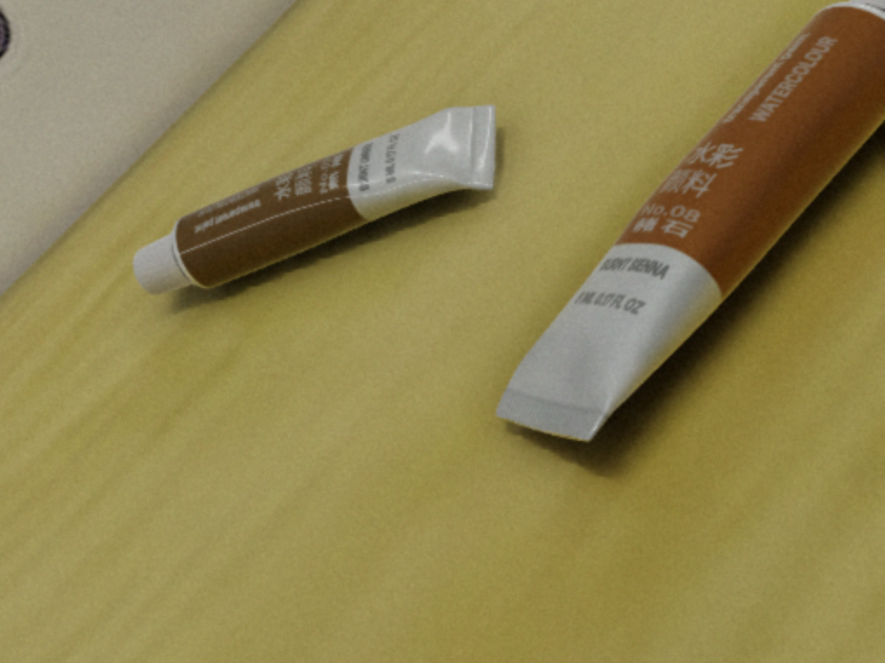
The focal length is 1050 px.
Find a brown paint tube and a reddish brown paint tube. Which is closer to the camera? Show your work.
Brown paint tube: pixel (224, 256), depth ~ 16.7 cm
Reddish brown paint tube: pixel (726, 229), depth ~ 10.0 cm
Comparison: 10.0 < 16.7
Closer to the camera: reddish brown paint tube
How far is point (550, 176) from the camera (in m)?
0.142
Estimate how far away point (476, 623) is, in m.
0.098
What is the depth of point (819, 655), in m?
0.077
